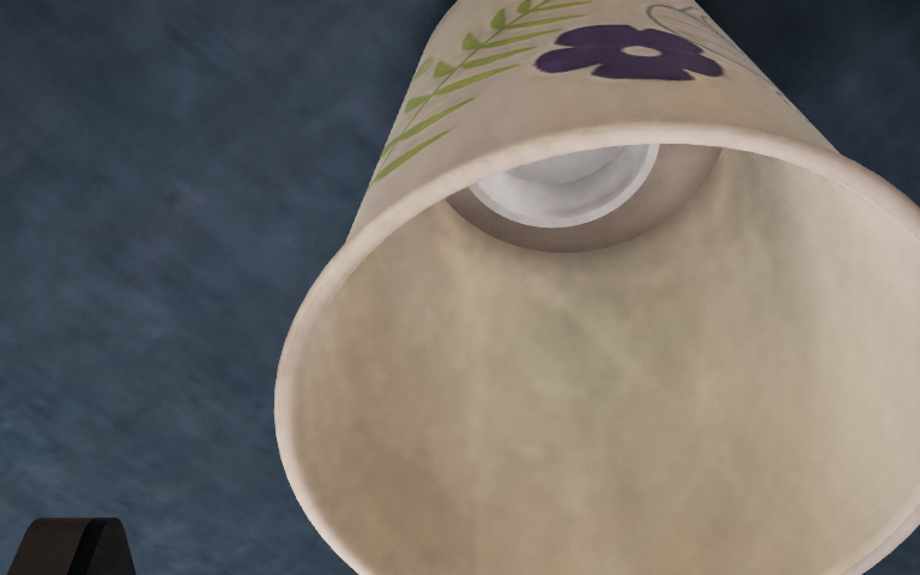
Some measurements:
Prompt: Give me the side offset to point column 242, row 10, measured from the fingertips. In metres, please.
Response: 0.047 to the left

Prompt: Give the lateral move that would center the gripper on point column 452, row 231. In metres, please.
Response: 0.013 to the left

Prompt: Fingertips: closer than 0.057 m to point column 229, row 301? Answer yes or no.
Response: No.

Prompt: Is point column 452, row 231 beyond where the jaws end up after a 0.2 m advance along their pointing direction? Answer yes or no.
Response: No.

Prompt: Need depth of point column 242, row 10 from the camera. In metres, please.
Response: 0.175

